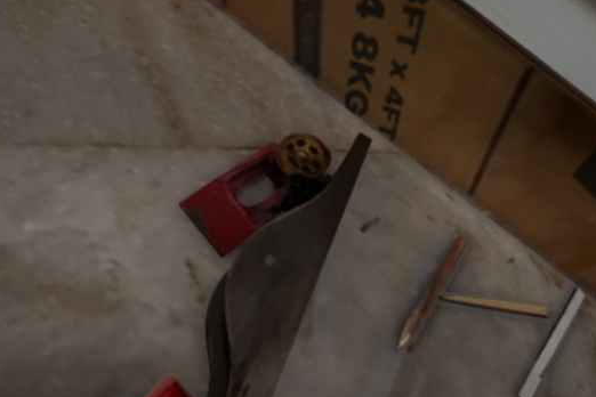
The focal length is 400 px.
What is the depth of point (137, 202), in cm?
20.4
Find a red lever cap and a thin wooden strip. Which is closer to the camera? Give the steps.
Red lever cap: pixel (224, 232), depth ≈ 20.8 cm
Thin wooden strip: pixel (501, 306), depth ≈ 25.6 cm
Comparison: 20.8 < 25.6
Closer to the camera: red lever cap
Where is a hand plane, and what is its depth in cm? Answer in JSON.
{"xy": [252, 304], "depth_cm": 15.1}
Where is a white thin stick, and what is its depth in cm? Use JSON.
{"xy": [531, 375], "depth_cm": 23.7}
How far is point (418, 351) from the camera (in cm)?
22.1
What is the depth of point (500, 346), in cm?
24.4
